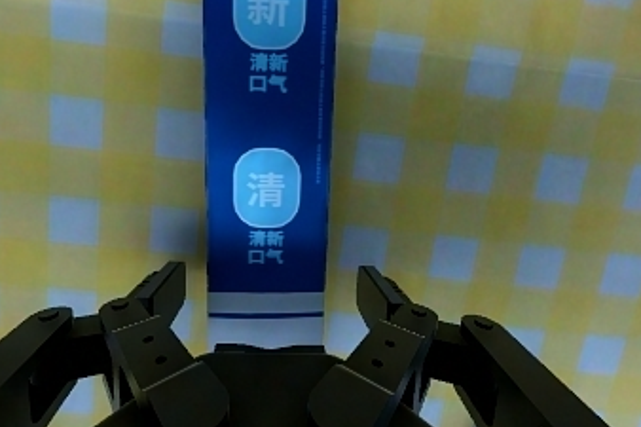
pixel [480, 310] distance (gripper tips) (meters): 0.136
